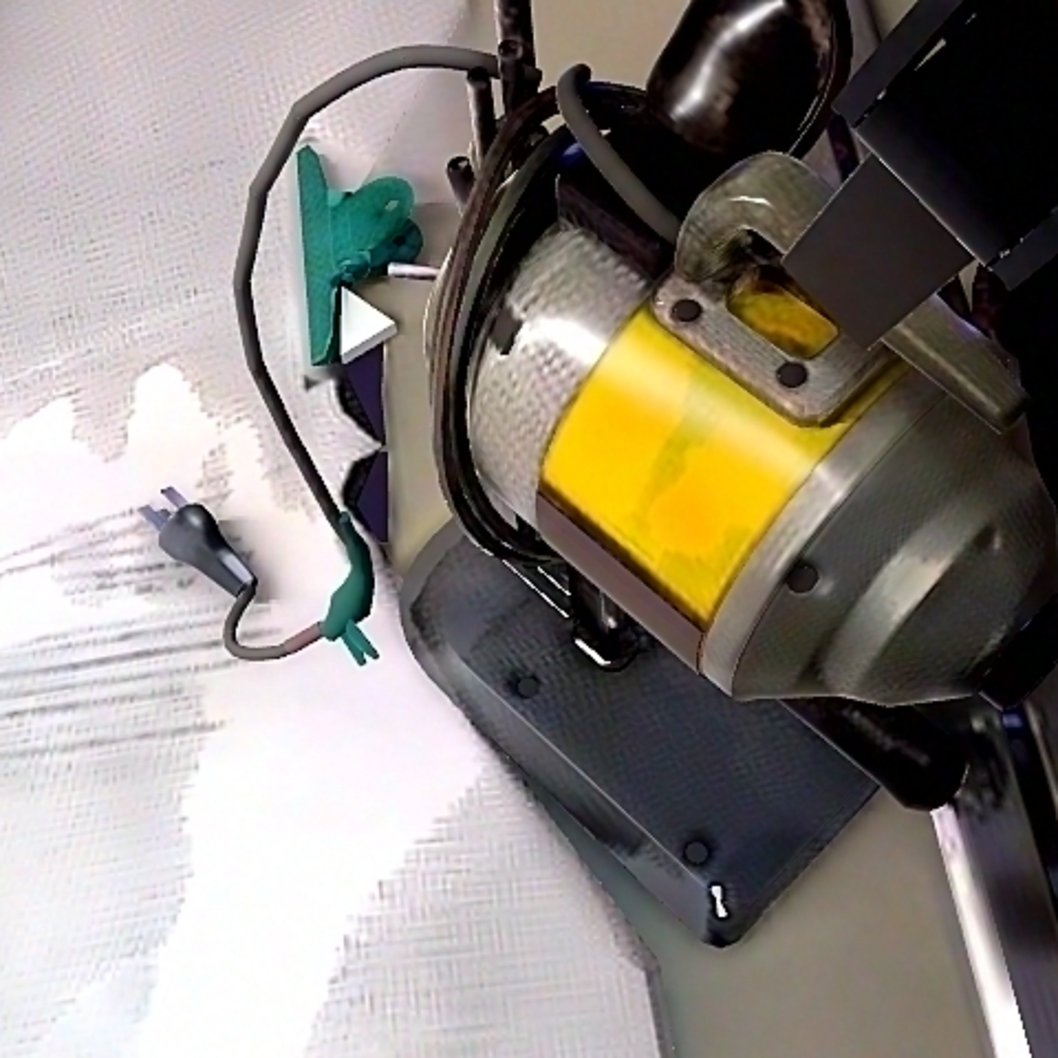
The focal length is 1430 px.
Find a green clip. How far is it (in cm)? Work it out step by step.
Position in the image: (340, 239)
Edge pixels: (304, 256), (420, 248)
Span in the image = √((420 − 304)² + (256 − 248)²) = 116 px
Actual span ≈ 6.0 cm
Depth = focal length × actual span / span in the image = 1430 × 6.0 / 116 = 74.0 cm
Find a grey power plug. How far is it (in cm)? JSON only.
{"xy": [192, 545], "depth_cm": 64.1}
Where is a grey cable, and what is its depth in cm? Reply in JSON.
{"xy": [342, 613], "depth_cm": 56.1}
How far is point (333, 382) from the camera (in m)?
0.70
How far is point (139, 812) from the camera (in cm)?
61.0
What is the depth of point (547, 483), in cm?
36.4
